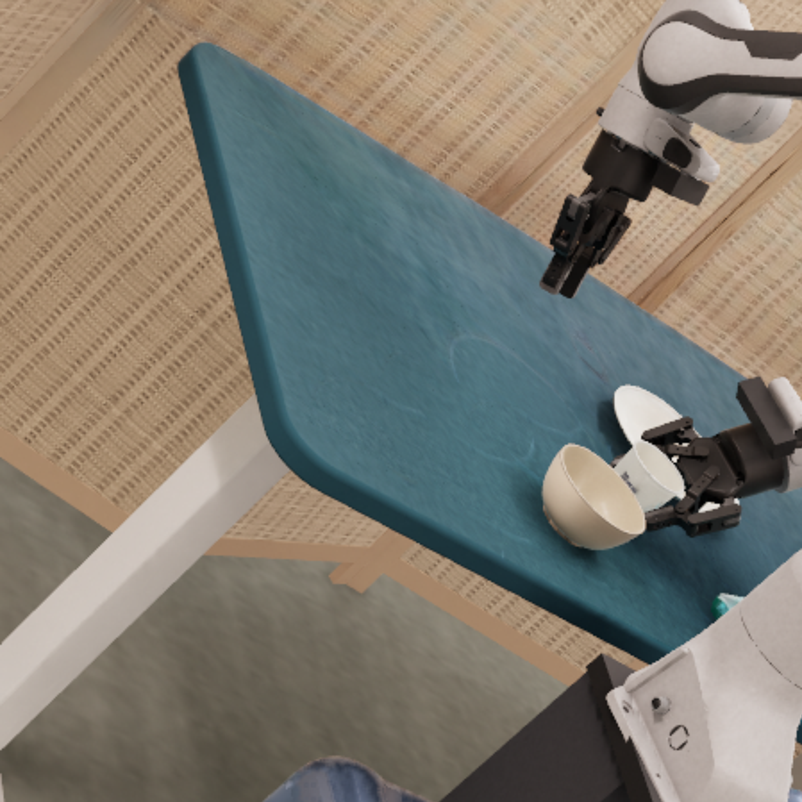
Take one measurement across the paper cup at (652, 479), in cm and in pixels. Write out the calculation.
Actual span ≈ 6.6 cm
Opposite edges: (630, 448), (667, 500)
Apparent span = √((667 - 630)² + (500 - 448)²) = 64 px
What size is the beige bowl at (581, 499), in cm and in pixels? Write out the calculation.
Actual span ≈ 10.7 cm
Opposite edges: (550, 466), (626, 542)
Apparent span = √((626 - 550)² + (542 - 466)²) = 107 px
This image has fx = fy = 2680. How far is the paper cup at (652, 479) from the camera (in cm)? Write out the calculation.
Depth = focal length · actual span / apparent span = 2680 · 6.6 / 64 = 276.4 cm
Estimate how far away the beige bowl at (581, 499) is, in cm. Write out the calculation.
Depth = focal length · actual span / apparent span = 2680 · 10.7 / 107 = 268.0 cm
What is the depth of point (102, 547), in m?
2.907
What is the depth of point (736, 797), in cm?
240.5
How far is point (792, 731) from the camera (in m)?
2.460
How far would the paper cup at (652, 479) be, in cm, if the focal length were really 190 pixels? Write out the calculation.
Depth = focal length · actual span / apparent span = 190 · 6.6 / 64 = 19.6 cm
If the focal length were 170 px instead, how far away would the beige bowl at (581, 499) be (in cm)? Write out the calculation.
Depth = focal length · actual span / apparent span = 170 · 10.7 / 107 = 17.0 cm
